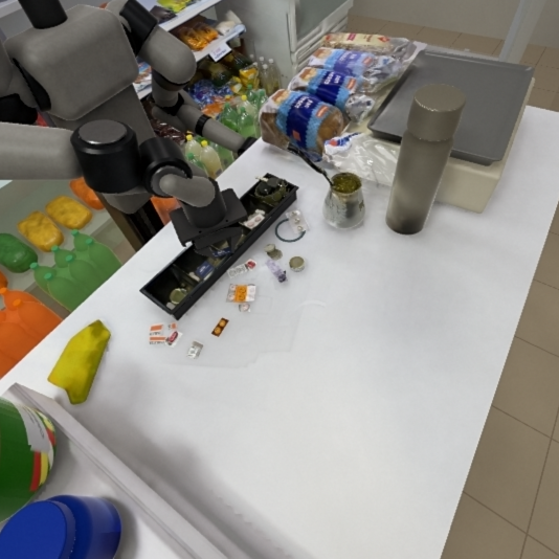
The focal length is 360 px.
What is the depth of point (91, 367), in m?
0.551
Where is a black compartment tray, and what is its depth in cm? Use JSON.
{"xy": [166, 283], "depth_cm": 63.1}
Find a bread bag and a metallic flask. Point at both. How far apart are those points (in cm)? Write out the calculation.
Bread bag: at (319, 126), depth ≈ 72.7 cm
Metallic flask: at (428, 150), depth ≈ 51.3 cm
Offset in the image plane ≈ 17.6 cm
Depth offset = 72.7 - 51.3 = 21.4 cm
Distance = sqrt(offset in the image plane^2 + depth offset^2) = sqrt(17.6^2 + 21.4^2) = 27.7 cm
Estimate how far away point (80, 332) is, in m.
0.592
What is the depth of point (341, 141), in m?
0.717
